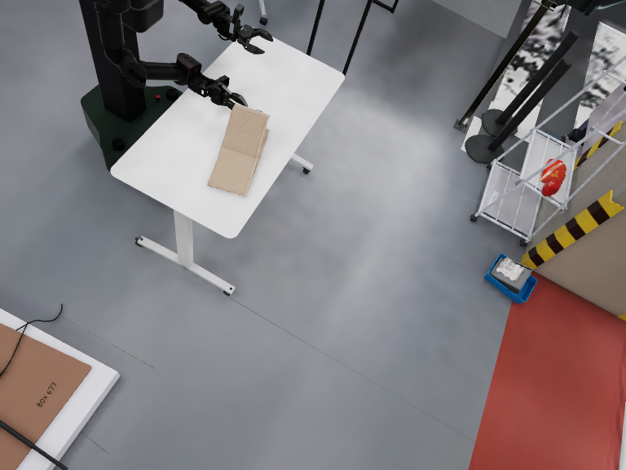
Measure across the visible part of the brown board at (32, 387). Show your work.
Physical size ≈ 30.8 cm
Edges: (4, 372), (64, 405)
Size in the image = √((64 - 4)² + (405 - 372)²) = 68 px
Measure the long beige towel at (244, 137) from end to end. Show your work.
Physical size ≈ 37.8 cm
Edges: (227, 190), (254, 109)
Size in the image = √((254 - 227)² + (190 - 109)²) = 85 px
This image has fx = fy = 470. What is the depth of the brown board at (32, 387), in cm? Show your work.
Distance = focal length × physical size / size in the image = 470 × 30.8 / 68 = 212.9 cm
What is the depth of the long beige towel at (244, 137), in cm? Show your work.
Distance = focal length × physical size / size in the image = 470 × 37.8 / 85 = 209.0 cm
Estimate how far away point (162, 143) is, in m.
2.061
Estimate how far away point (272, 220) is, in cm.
291.2
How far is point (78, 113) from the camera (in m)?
2.975
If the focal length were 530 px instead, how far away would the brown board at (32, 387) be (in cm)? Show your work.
Distance = focal length × physical size / size in the image = 530 × 30.8 / 68 = 240.1 cm
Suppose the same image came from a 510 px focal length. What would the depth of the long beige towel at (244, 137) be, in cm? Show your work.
Distance = focal length × physical size / size in the image = 510 × 37.8 / 85 = 226.8 cm
